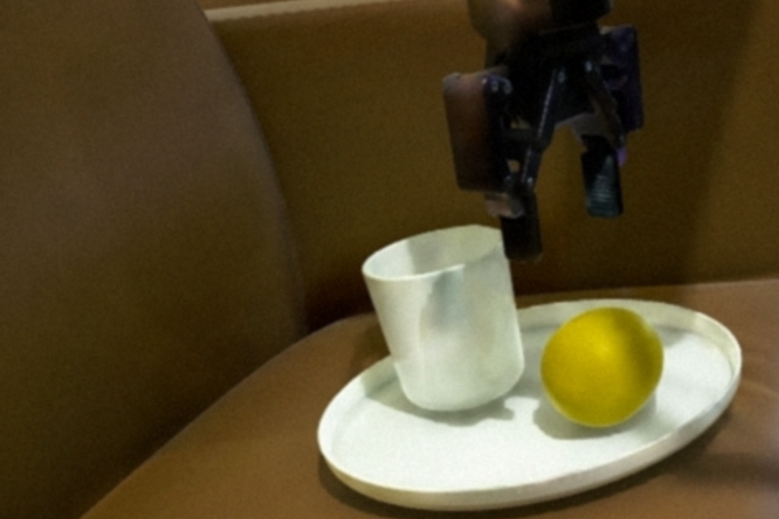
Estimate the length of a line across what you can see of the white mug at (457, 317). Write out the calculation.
Physical span ≈ 8.4 cm
Edges: (383, 336), (514, 303)
Apparent span = √((514 − 383)² + (336 − 303)²) = 135 px
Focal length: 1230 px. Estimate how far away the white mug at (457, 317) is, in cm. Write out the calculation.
Depth = focal length × physical span / apparent span = 1230 × 8.4 / 135 = 76.5 cm
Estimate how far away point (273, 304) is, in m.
1.095
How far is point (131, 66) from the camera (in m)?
0.939
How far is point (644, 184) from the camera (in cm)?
101.3
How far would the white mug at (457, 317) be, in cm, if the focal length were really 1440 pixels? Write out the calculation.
Depth = focal length × physical span / apparent span = 1440 × 8.4 / 135 = 89.6 cm
